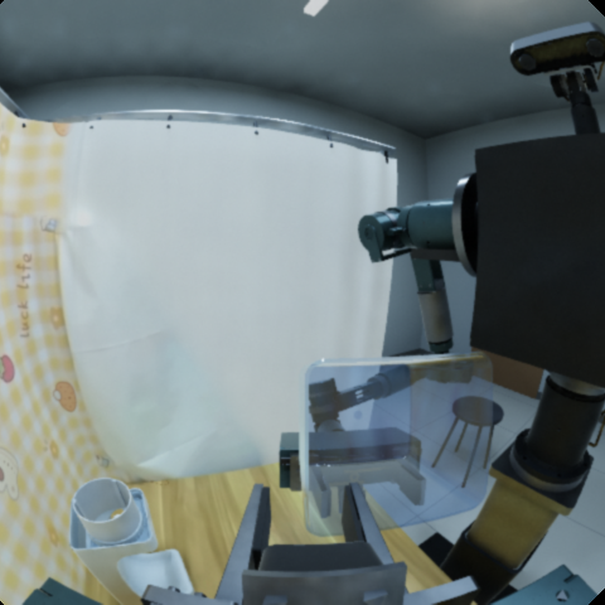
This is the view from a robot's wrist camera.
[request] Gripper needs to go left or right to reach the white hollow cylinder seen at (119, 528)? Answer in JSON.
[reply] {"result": "left"}
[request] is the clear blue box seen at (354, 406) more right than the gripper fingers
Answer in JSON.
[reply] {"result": true}
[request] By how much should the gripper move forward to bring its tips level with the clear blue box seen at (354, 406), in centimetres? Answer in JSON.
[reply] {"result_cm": 13.3}
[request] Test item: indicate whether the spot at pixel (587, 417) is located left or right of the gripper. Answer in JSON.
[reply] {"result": "right"}
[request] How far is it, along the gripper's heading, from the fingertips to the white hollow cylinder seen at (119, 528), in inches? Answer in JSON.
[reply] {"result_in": 3.9}
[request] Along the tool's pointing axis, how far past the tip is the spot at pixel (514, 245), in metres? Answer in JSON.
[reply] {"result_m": 0.159}
